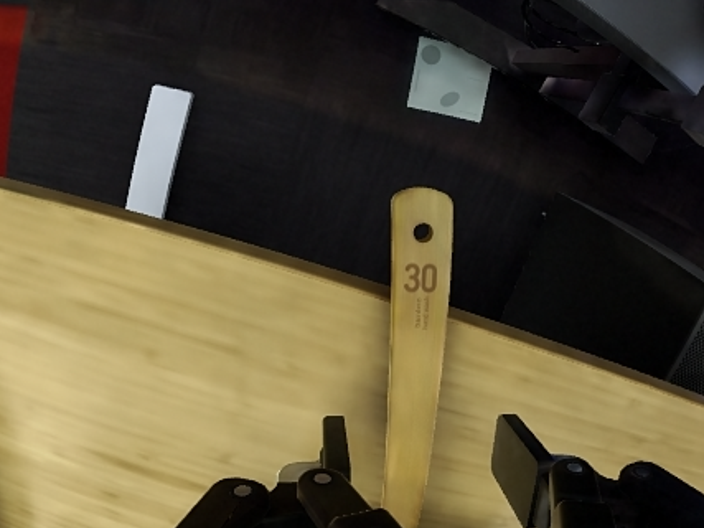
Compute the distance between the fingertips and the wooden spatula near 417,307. 5.7 cm
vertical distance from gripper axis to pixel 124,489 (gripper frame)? Down 7.7 cm
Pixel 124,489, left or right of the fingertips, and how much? Left 14.2 cm
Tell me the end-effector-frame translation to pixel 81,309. Left 14.2 cm, then up 3.1 cm, then forward 5.8 cm
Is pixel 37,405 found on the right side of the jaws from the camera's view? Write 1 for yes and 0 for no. 0
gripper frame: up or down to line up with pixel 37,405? Down
